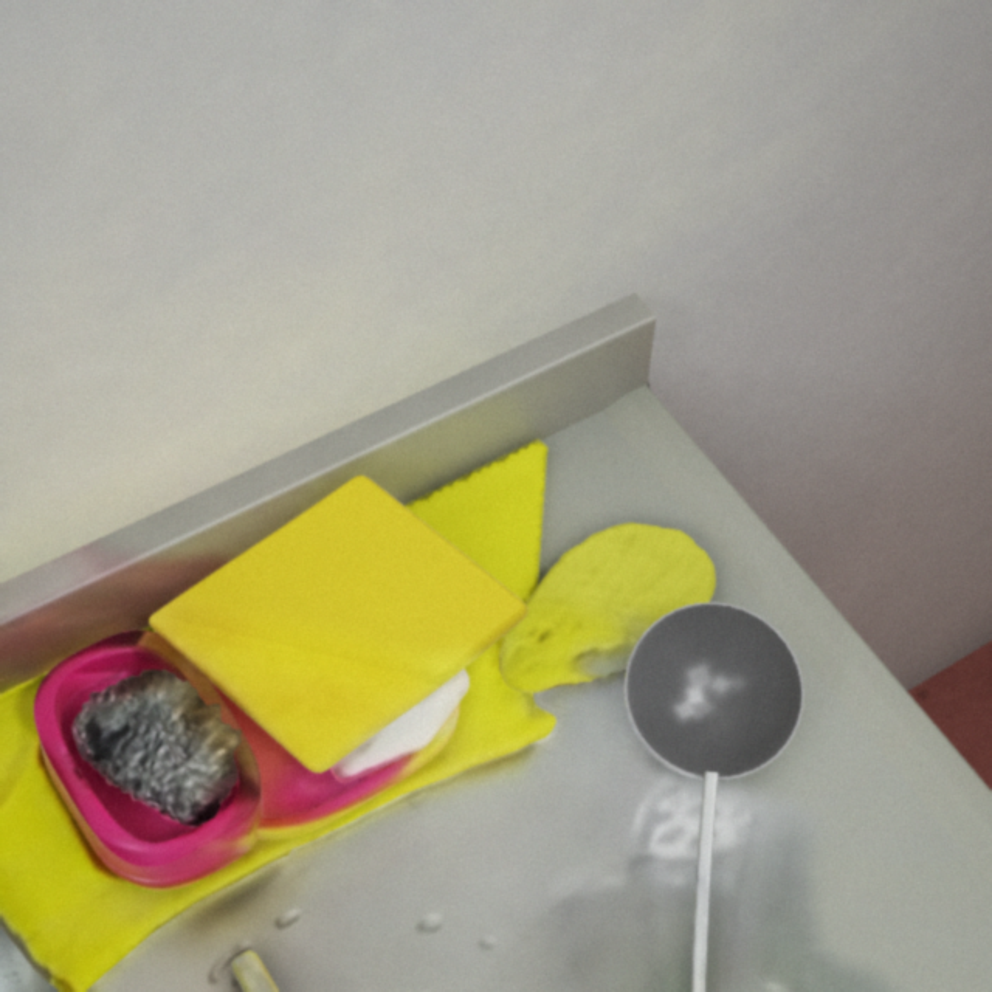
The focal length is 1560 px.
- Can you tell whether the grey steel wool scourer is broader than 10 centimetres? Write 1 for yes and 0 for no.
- 0
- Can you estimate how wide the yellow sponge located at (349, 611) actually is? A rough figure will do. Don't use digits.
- Thirteen centimetres.
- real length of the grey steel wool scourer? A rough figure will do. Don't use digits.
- Eight centimetres.
